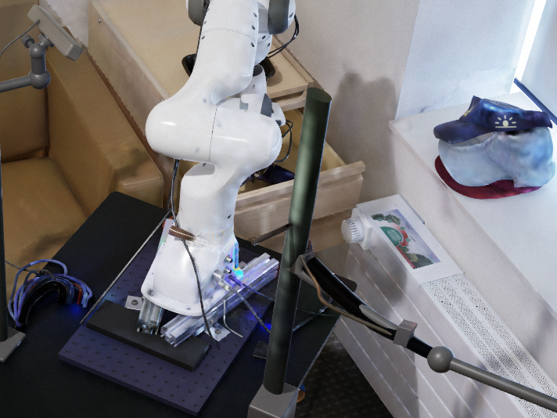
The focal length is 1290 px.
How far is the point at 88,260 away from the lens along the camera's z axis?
2.73 m

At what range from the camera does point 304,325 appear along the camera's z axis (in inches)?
104.32

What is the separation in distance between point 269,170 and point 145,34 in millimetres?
519

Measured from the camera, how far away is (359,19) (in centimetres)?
322.3

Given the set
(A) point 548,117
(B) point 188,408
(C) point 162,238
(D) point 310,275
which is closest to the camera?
(D) point 310,275

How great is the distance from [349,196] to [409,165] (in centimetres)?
17.9

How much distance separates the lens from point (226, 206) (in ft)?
8.20

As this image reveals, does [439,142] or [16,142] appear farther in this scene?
[16,142]

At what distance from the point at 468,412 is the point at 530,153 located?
60.4 centimetres

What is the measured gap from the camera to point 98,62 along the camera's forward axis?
355.4cm

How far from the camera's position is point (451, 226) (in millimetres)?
3042

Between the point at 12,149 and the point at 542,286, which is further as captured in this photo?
the point at 12,149

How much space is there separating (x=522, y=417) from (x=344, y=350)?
0.98 metres

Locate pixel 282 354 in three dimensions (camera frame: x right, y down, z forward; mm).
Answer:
(6, 269, 2380)

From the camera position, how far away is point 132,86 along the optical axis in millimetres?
3373

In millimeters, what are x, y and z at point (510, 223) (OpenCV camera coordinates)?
(523, 33, 2916)

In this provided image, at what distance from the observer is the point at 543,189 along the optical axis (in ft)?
9.92
